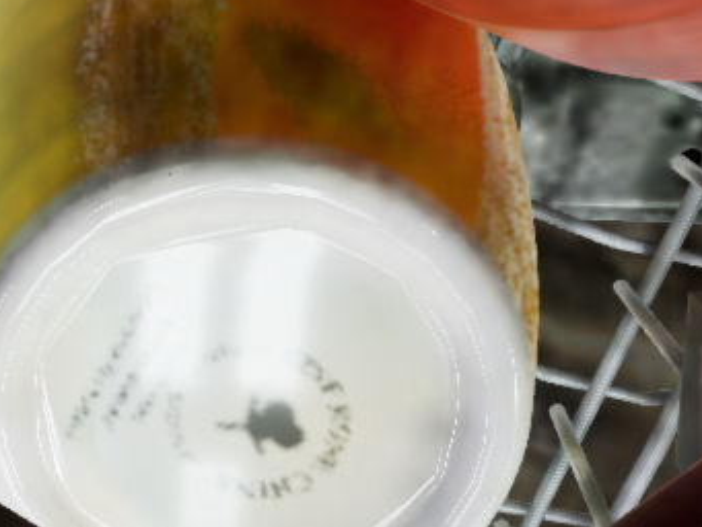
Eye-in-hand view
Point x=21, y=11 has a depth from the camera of 19 cm.
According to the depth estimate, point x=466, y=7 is 16 cm from the camera.
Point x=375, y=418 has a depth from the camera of 17 cm.
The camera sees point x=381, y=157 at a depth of 15 cm.
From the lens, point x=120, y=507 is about 17 cm away.
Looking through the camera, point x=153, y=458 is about 17 cm away.
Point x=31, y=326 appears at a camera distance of 15 cm.
